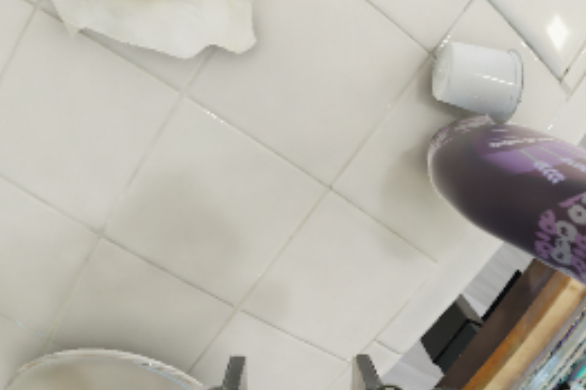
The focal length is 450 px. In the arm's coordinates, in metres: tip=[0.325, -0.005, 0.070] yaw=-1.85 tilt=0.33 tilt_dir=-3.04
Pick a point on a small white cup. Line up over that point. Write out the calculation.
Small white cup: at (469, 74)
Spot straight below the gripper: (274, 251)
Gap right in the image ≈ 0.109 m
Gap up in the image ≈ 0.128 m
Image right, in the arm's axes = (cos(yaw), sin(yaw)) = (cos(-1.85), sin(-1.85)) = (-0.276, -0.961)
Image up, in the arm's axes = (-sin(yaw), cos(yaw)) = (0.961, -0.276)
Move = gap right × image right + gap up × image up = 0.109 × (-0.276, -0.961) + 0.128 × (0.961, -0.276) = (0.093, -0.140) m
Target = tip + move = (0.325, -0.005) + (0.093, -0.140) = (0.418, -0.145) m
Distance to move = √(0.093² + (-0.140)²) = 0.168 m
Lined up already (within 0.02 m)? 0.168 ≥ 0.02, so no
